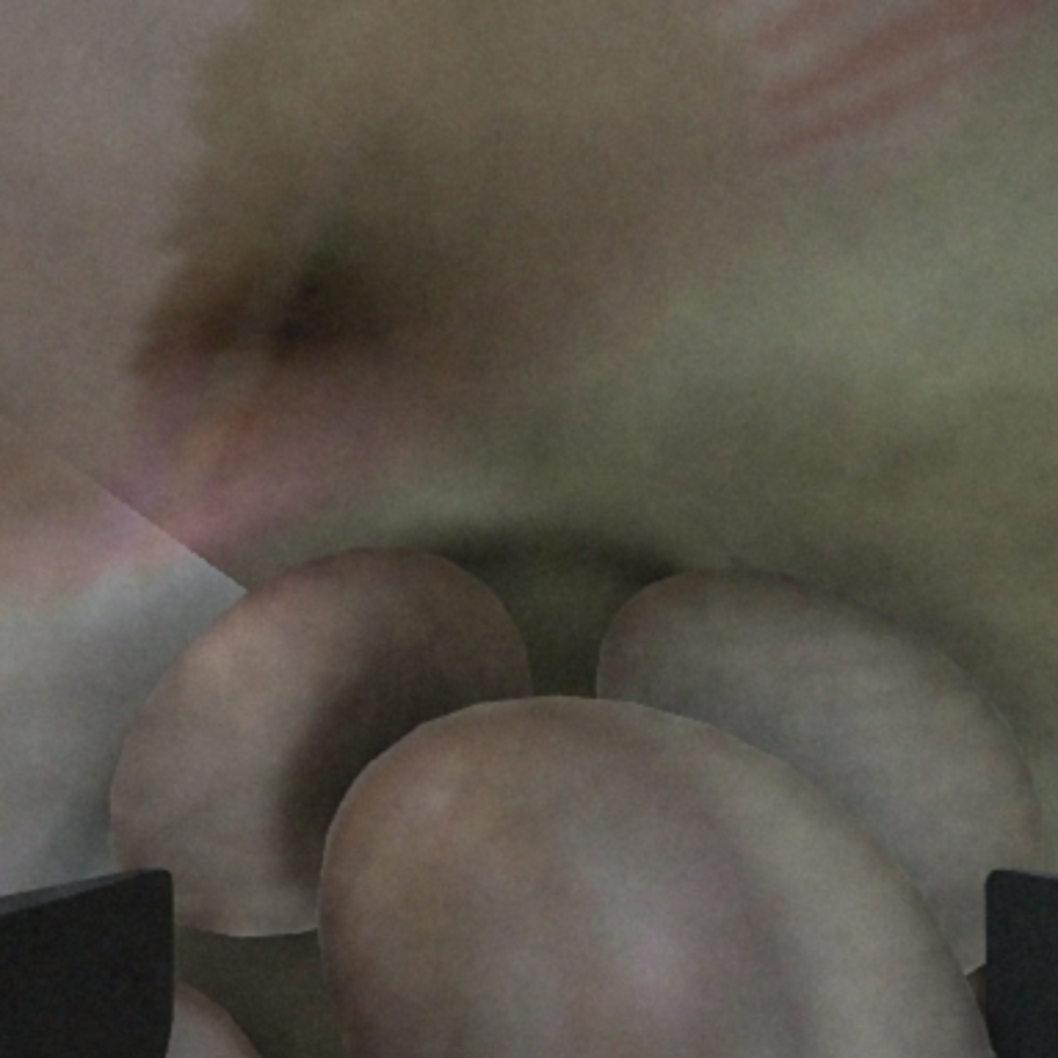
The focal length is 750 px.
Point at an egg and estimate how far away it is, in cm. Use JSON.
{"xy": [653, 982], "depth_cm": 4.6}
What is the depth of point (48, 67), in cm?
4.4
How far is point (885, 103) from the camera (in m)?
0.047
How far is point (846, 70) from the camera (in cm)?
4.6
